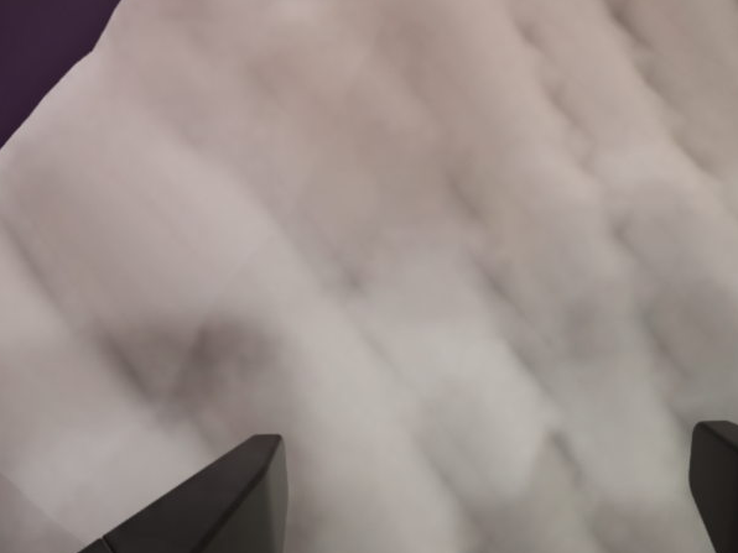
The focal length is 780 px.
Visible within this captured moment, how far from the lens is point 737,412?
13.6 cm

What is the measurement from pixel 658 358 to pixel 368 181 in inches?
2.59

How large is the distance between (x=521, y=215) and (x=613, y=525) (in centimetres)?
5.8

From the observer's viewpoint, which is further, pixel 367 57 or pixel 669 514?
pixel 367 57

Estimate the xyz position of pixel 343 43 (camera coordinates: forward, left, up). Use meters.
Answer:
(0.163, 0.005, 0.049)

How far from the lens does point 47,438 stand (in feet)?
0.477

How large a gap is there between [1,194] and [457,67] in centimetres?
10.6

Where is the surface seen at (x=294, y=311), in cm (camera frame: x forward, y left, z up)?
(15.5, 1.5, -0.7)

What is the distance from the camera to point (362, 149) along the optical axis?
0.160 meters

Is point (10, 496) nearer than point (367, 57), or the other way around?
point (10, 496)

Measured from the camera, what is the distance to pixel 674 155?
0.489 ft

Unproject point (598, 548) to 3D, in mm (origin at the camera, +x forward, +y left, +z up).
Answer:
(133, -39, -47)

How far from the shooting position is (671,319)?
0.140 metres

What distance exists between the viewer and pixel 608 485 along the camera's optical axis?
137 millimetres

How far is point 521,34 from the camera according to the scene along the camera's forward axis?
0.527 ft

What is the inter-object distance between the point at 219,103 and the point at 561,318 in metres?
0.089

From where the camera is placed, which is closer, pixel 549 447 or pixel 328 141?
pixel 549 447

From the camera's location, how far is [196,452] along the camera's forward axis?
148 millimetres

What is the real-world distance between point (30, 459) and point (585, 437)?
10.1 cm

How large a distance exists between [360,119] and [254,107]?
0.096 feet

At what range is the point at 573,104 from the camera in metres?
0.155
